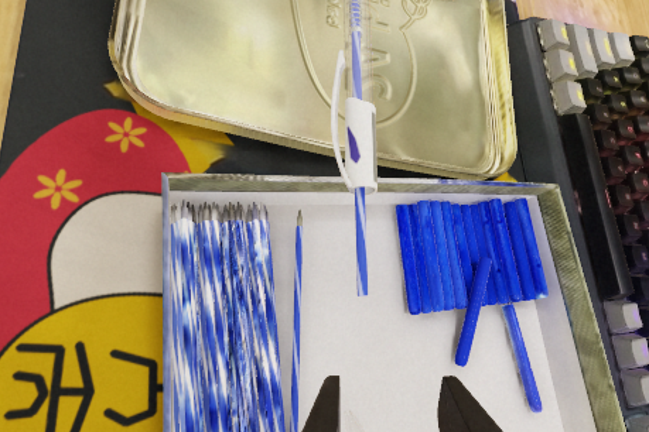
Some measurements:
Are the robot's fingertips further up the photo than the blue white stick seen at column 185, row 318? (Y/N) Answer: N
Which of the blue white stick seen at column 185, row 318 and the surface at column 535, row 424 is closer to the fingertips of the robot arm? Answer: blue white stick seen at column 185, row 318
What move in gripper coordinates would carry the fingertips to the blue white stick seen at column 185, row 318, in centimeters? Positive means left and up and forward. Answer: (7.2, -2.4, 5.3)
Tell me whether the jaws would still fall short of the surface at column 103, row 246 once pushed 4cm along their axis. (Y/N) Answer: Y
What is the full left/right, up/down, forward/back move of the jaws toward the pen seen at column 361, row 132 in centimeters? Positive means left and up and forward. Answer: (0.6, 4.7, 5.7)
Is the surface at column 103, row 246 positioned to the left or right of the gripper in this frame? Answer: left
